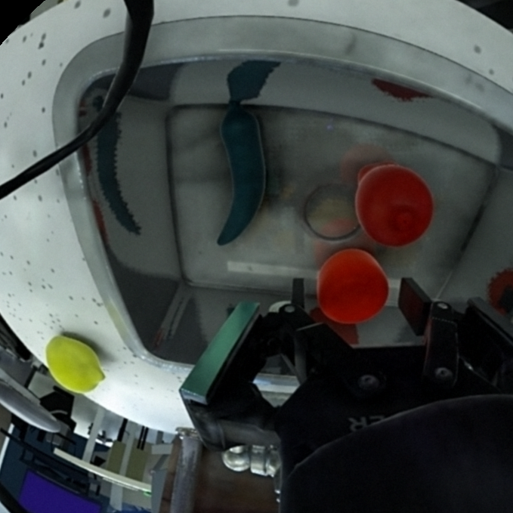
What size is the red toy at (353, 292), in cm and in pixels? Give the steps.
True size ~ 4.8 cm
Endpoints: (353, 249), (353, 323)
Size in pixels = 323 - 249 = 74 px
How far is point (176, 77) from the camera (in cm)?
6.5
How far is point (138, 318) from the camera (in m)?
0.137
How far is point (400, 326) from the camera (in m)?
0.199
